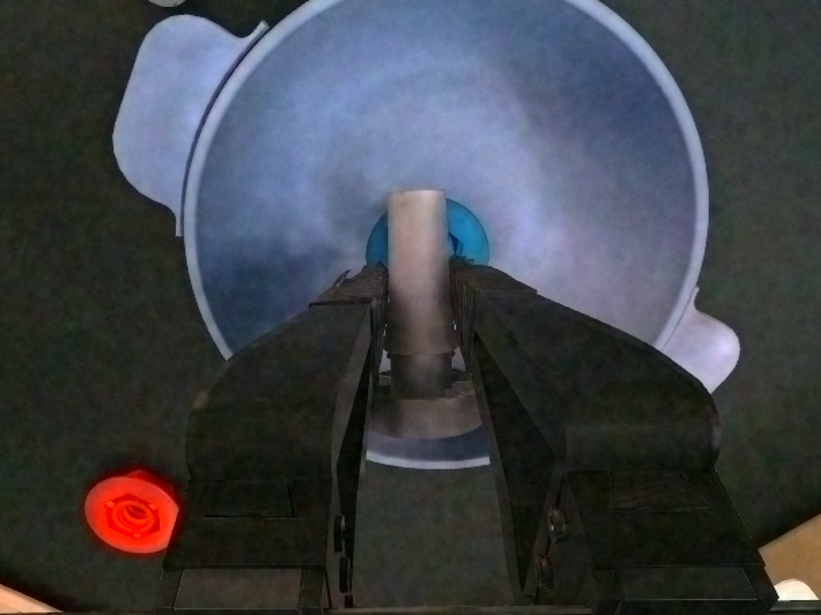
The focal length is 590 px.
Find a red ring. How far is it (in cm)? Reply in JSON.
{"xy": [135, 508], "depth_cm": 23.6}
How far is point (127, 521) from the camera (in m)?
0.230
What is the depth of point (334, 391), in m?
0.081
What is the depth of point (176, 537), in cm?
7.2
